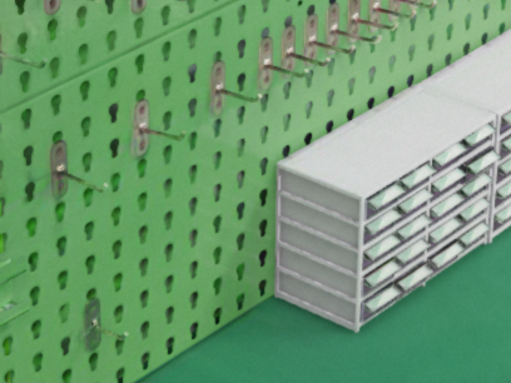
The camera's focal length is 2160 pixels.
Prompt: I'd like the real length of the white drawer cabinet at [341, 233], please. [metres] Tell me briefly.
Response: Maybe 0.40 meters.

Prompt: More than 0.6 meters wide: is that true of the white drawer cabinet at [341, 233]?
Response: No

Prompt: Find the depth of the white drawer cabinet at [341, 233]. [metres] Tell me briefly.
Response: 3.04 meters from the camera.

